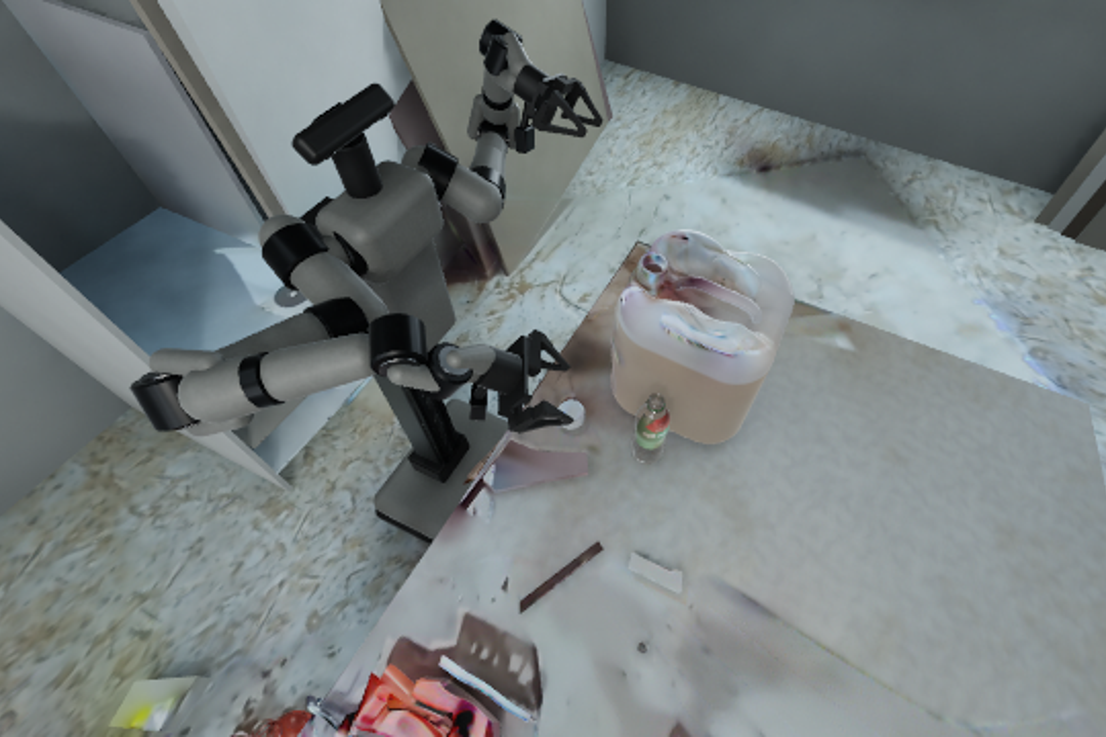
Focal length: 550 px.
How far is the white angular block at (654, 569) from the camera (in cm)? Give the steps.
Actual size: about 9.3 cm
Edges: (631, 558), (682, 583)
Apparent size = sqrt((682 - 631)^2 + (583 - 558)^2) = 57 px
Depth = focal length * actual size / apparent size = 550 * 9.3 / 57 = 89.7 cm
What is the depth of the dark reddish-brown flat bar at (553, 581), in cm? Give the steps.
Actual size: about 16.4 cm
Edges: (520, 607), (601, 544)
Apparent size = sqrt((601 - 520)^2 + (607 - 544)^2) = 103 px
Depth = focal length * actual size / apparent size = 550 * 16.4 / 103 = 87.6 cm
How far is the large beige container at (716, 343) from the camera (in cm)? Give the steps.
Actual size: about 27.1 cm
Edges: (617, 301), (770, 366)
Apparent size = sqrt((770 - 617)^2 + (366 - 301)^2) = 166 px
Depth = focal length * actual size / apparent size = 550 * 27.1 / 166 = 89.8 cm
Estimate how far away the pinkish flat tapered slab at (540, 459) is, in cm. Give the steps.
Actual size: about 16.5 cm
Edges: (489, 469), (578, 452)
Apparent size = sqrt((578 - 489)^2 + (469 - 452)^2) = 91 px
Depth = focal length * actual size / apparent size = 550 * 16.5 / 91 = 99.7 cm
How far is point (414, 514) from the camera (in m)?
1.77
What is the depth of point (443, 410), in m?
1.63
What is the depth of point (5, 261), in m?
1.16
